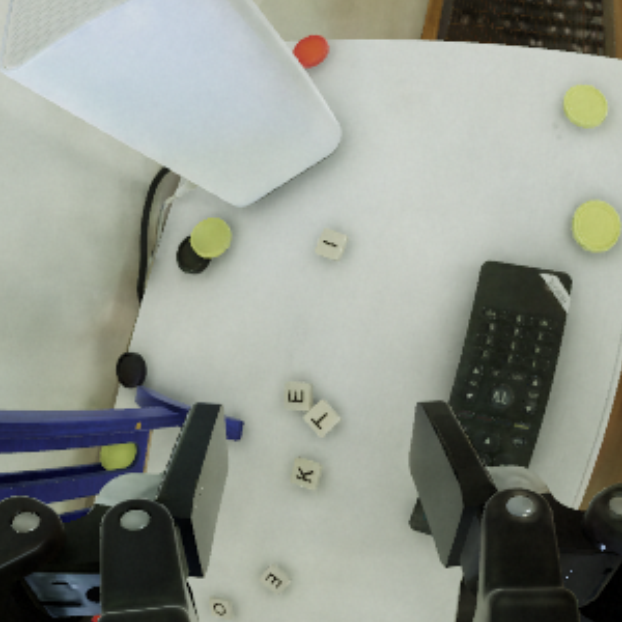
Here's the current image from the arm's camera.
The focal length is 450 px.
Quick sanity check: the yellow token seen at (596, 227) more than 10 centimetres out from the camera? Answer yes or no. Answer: yes
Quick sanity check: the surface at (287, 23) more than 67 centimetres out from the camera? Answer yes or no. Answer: no
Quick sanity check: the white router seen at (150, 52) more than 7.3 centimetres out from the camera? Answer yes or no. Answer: yes
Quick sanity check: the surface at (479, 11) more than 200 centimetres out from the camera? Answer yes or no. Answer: no
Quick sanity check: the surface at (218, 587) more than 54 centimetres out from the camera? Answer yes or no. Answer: no
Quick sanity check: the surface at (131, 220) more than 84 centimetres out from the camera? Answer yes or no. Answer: no
